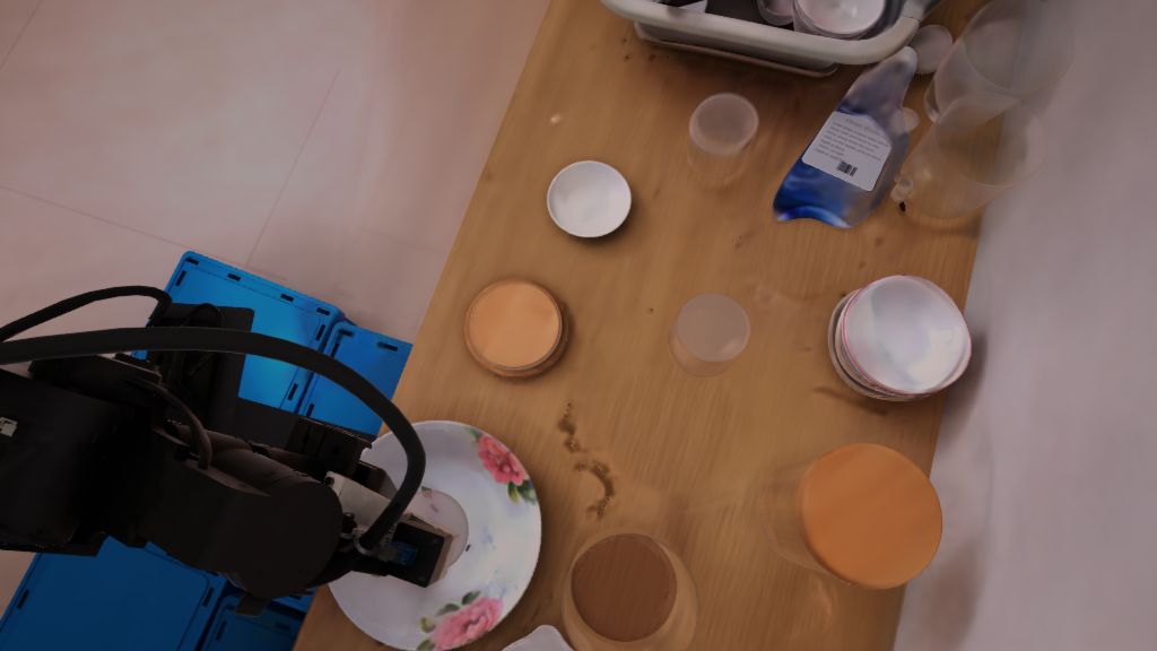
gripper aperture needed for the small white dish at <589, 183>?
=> 8.8 centimeters.
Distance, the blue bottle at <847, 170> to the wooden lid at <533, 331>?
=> 35.5 centimeters.
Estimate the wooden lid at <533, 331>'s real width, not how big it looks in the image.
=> 10.4 centimeters.
